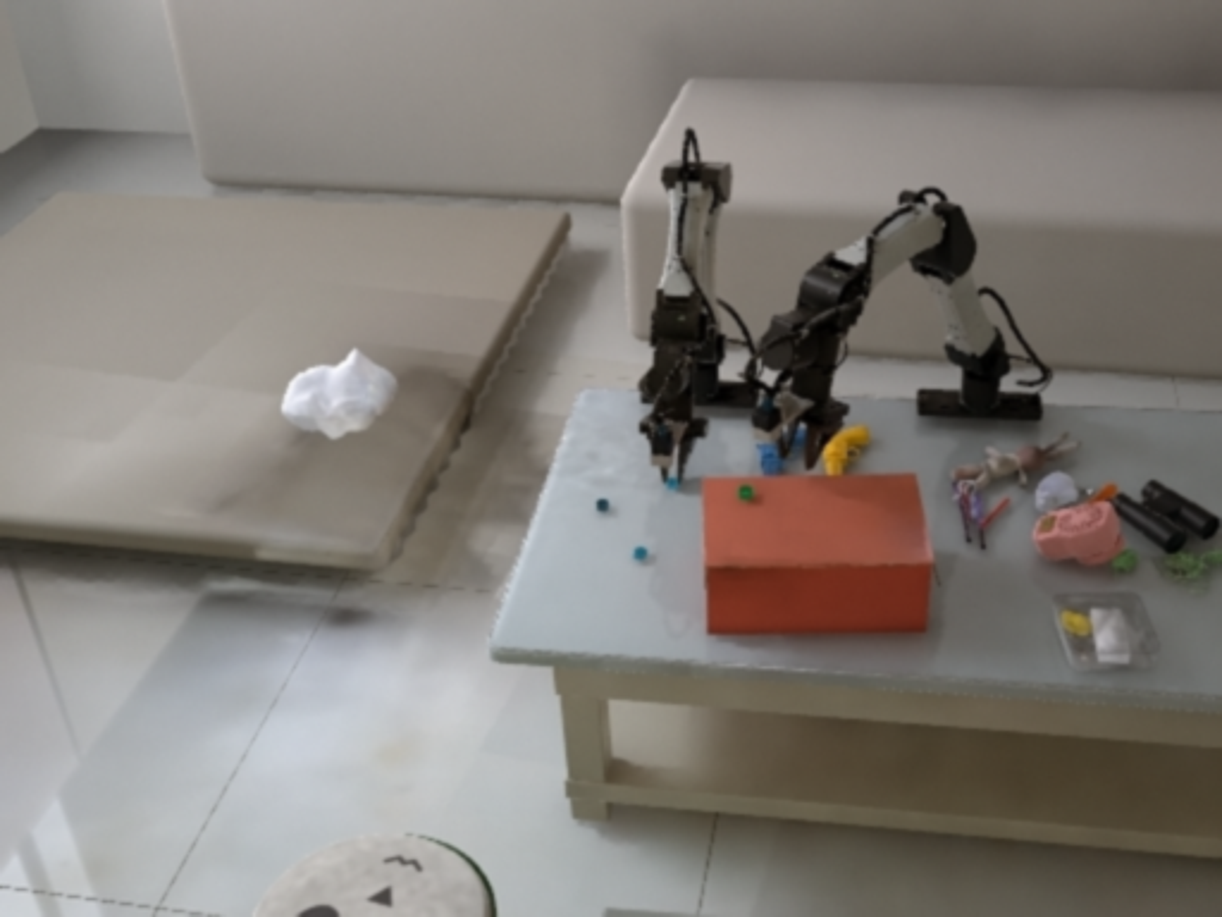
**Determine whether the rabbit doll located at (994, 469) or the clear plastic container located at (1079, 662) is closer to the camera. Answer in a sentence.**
The clear plastic container is closer.

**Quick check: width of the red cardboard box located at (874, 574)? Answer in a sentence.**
I'd estimate 0.30 m.

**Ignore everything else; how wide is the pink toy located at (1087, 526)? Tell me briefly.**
0.11 m wide.

